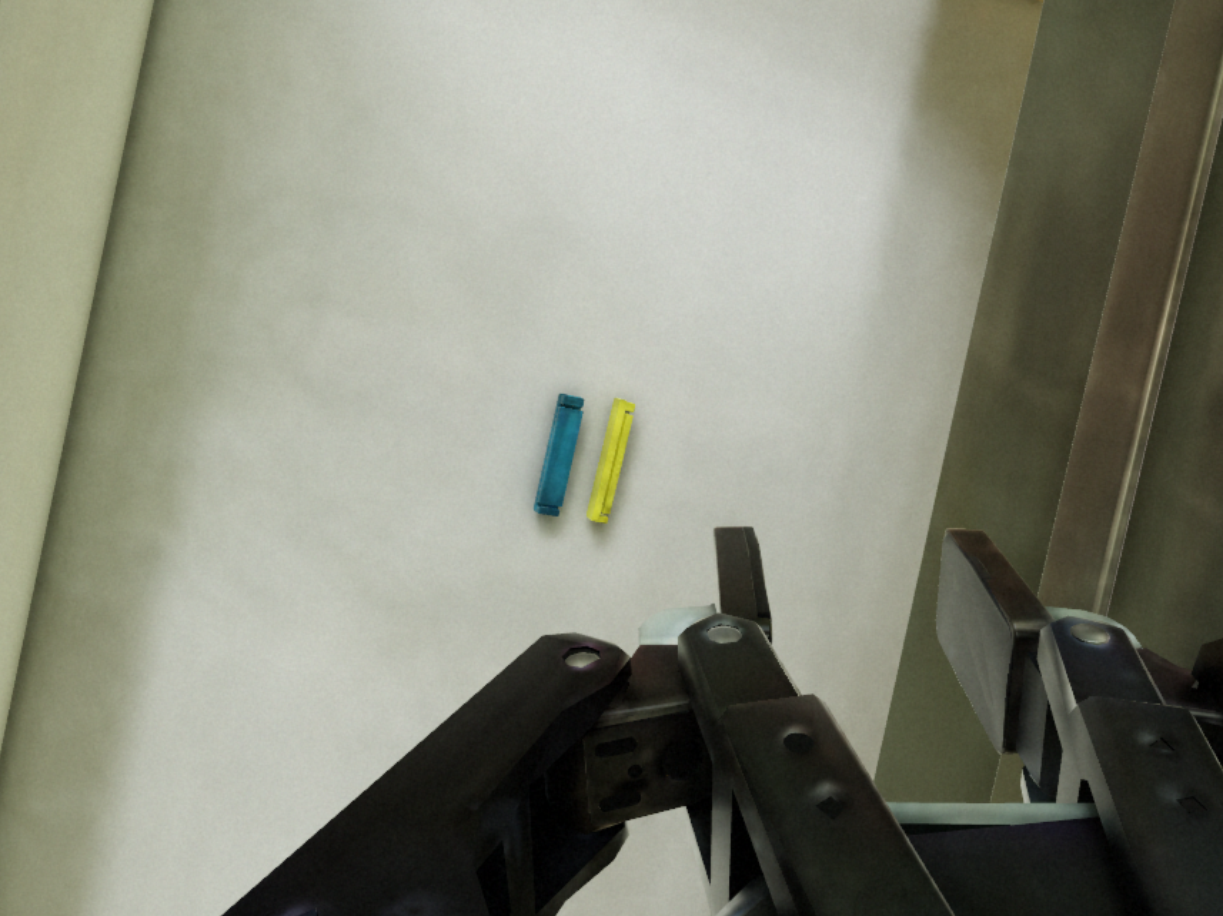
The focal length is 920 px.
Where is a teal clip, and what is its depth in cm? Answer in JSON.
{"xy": [552, 498], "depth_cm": 47.0}
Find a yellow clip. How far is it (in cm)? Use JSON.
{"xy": [607, 475], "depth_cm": 47.8}
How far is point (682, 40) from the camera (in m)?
0.48
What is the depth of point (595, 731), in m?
0.11
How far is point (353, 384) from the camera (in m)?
0.44
